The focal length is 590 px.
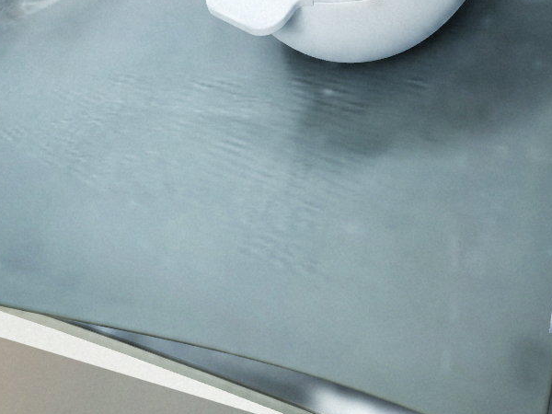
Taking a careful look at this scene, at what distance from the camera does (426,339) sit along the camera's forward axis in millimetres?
200

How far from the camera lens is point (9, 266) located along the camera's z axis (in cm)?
25.0

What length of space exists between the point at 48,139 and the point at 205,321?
0.429ft

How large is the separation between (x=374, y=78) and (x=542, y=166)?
84 mm

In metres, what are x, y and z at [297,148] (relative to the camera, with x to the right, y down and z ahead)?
(0.009, -0.025, 0.255)

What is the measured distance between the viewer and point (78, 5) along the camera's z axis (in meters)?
0.342

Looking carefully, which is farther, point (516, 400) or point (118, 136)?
point (118, 136)

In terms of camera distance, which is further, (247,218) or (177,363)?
(247,218)

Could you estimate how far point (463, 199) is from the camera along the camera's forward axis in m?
0.226

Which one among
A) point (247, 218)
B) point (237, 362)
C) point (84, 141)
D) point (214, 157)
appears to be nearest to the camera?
point (237, 362)

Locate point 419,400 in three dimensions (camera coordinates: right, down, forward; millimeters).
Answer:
(46, 63, 190)

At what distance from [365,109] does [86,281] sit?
0.453 feet

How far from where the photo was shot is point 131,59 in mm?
308

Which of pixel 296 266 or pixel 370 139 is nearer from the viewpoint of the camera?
pixel 296 266

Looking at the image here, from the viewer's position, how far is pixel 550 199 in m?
0.219

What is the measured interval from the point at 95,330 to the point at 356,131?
5.25 inches

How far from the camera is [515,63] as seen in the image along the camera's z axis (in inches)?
10.16

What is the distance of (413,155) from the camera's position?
24.2cm

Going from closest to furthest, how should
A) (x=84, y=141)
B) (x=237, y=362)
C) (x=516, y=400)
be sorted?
(x=516, y=400) → (x=237, y=362) → (x=84, y=141)

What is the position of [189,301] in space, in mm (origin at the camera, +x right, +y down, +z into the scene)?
(-32, 36, 225)

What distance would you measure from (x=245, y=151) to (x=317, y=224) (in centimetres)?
5.1

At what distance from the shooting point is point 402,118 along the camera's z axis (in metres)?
0.253

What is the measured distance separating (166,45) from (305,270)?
0.154m
